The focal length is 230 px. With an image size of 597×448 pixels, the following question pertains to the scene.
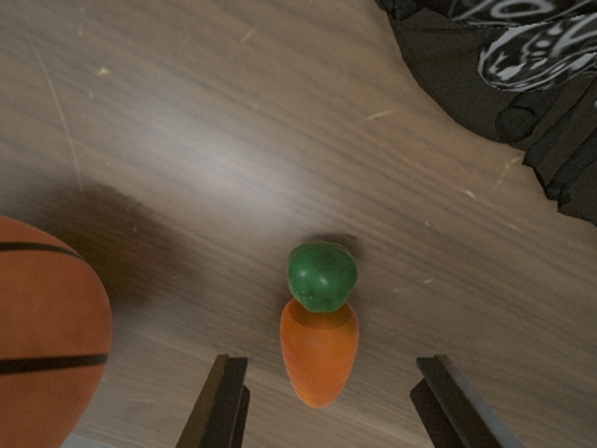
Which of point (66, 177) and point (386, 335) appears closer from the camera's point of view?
point (66, 177)

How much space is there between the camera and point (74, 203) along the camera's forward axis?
119 millimetres

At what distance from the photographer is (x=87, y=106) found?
0.349ft

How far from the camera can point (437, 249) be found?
0.134 m

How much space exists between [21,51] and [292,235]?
5.77 inches

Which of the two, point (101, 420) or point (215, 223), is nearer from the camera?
point (215, 223)

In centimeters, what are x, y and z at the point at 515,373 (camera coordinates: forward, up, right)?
(16.3, -10.2, 14.8)

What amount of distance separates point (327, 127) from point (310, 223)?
0.160ft

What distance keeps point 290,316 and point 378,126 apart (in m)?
0.101

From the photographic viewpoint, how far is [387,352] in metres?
0.154

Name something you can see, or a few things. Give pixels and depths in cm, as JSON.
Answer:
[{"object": "orange carrot", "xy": [319, 361], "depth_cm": 10.2}]

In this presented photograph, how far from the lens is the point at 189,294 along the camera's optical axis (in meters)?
0.136

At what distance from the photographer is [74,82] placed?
104mm

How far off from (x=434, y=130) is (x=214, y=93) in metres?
0.106

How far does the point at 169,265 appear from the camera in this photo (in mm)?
131

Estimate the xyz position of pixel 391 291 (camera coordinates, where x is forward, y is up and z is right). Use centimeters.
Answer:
(14.1, -4.1, 5.5)

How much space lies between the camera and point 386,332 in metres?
0.149

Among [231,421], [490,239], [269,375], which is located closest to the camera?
[231,421]
